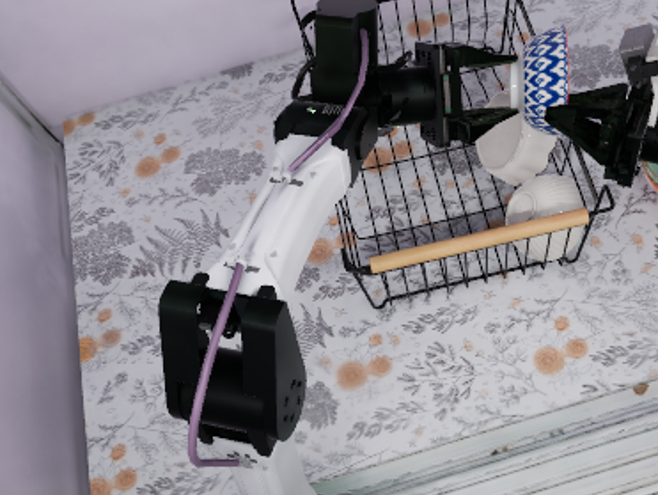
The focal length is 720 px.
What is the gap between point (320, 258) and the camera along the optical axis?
1.04 metres

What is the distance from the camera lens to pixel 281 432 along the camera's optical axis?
1.790 ft

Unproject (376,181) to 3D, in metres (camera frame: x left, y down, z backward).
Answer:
(-0.074, -0.098, -1.085)

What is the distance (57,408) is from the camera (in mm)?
985

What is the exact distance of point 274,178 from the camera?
600 millimetres

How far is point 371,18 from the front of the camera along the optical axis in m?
0.67

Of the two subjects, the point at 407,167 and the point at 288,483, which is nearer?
the point at 288,483

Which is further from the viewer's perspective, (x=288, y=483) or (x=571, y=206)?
(x=571, y=206)

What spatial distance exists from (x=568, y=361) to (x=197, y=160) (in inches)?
25.34

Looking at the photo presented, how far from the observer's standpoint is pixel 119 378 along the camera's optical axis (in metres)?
1.02

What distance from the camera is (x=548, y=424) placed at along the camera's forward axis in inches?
34.99

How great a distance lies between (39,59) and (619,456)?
0.99 m

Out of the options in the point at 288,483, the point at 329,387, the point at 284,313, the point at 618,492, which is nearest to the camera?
the point at 284,313

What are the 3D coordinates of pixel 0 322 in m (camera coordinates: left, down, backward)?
(0.398, 0.093, -0.926)

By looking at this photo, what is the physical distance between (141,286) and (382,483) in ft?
1.49

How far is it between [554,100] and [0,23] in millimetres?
792

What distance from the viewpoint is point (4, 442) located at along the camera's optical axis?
849 mm
